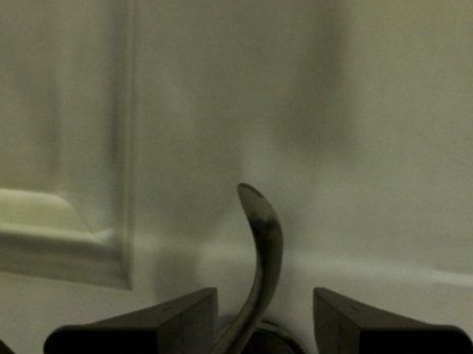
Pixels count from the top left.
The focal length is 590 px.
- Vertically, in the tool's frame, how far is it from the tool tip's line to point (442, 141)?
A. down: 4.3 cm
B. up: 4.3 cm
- B
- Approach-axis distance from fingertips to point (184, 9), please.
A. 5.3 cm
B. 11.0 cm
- B
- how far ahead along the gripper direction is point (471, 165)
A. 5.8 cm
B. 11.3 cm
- A
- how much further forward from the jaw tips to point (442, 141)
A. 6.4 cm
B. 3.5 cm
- A
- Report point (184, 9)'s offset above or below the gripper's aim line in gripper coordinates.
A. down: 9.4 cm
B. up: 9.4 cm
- B
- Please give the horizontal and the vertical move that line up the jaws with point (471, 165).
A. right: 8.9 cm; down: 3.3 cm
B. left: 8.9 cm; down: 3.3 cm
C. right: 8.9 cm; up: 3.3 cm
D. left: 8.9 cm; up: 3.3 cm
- C
